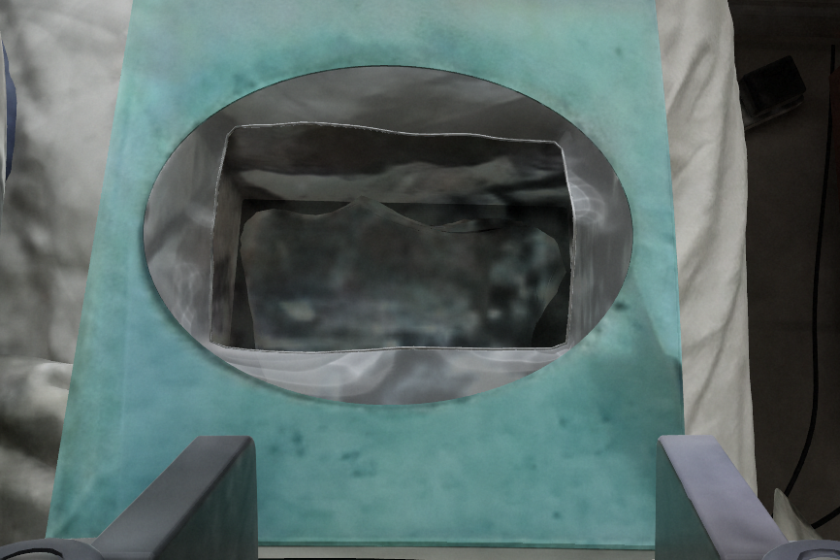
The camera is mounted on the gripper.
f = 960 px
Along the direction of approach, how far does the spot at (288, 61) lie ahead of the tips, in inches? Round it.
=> 3 inches
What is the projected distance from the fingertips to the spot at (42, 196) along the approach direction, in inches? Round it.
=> 8 inches
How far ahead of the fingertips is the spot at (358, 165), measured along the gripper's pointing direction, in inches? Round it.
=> 7 inches
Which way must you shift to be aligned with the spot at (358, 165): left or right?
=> left
